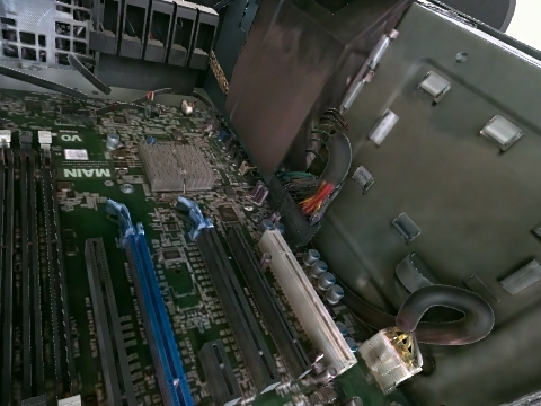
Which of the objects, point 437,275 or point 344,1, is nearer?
point 437,275

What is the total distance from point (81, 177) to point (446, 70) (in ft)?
0.67

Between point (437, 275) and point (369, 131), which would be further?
point (369, 131)

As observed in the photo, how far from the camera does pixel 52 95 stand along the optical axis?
9.49 inches

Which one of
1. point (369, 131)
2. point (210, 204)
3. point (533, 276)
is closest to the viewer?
point (533, 276)

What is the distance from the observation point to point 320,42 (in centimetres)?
19.6

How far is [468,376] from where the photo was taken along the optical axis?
6.57 inches

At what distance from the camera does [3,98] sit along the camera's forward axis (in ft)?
0.71

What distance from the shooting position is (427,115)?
0.584 feet

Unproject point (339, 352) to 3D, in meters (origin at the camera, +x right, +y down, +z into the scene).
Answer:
(0.033, 0.072, 0.168)

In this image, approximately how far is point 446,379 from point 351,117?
148 mm

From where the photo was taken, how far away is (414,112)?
184mm

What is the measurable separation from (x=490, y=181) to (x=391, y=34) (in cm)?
9.0

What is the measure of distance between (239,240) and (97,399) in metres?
0.10

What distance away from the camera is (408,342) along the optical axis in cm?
17.4

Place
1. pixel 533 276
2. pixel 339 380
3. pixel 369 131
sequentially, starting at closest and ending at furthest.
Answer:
pixel 533 276 < pixel 339 380 < pixel 369 131

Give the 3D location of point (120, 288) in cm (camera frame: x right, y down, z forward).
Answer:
(-7.3, 4.1, 15.7)

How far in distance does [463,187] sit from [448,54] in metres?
0.06

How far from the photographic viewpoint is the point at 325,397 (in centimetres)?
16.3

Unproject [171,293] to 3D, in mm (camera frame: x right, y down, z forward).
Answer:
(-50, 46, 167)

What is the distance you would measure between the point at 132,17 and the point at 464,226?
10.99 inches

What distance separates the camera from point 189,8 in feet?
0.90

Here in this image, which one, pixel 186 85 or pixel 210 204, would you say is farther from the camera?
pixel 186 85
